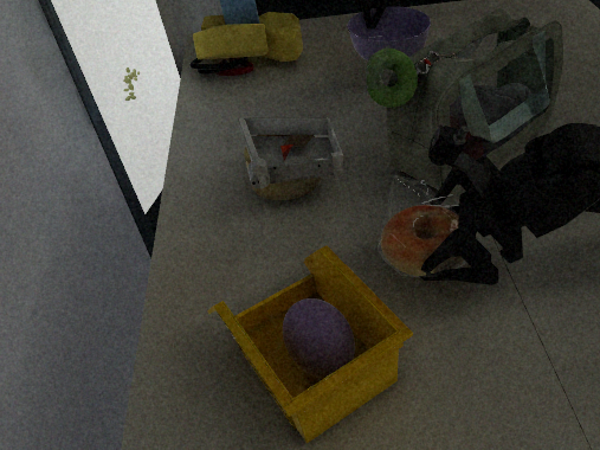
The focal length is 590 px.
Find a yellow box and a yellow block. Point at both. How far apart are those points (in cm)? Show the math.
Yellow box: pixel (365, 314), depth: about 55.0 cm
Yellow block: pixel (245, 34), depth: about 97.0 cm
Difference in the image plane: about 44.0 cm
Depth difference = 97.0 - 55.0 = 42.0 cm
Straight-line distance = sqrt(difference in the image plane^2 + depth difference^2) = sqrt(44.0^2 + 42.0^2) = 60.8 cm
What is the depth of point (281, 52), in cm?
100.6
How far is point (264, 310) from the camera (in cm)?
60.5
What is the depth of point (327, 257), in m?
0.57
